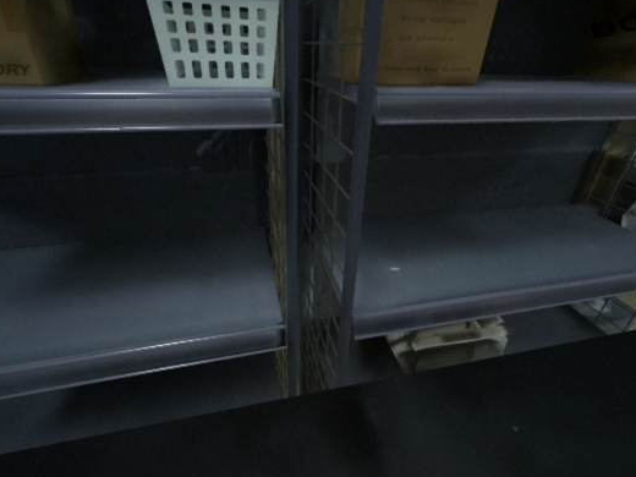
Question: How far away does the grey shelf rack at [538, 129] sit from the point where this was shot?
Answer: approx. 69.5 cm

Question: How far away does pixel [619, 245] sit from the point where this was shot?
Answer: approx. 67.5 cm

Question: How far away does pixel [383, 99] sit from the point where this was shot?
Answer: approx. 32.3 cm

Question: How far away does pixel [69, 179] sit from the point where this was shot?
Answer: approx. 57.9 cm

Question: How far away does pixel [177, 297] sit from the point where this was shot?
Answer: approx. 51.5 cm

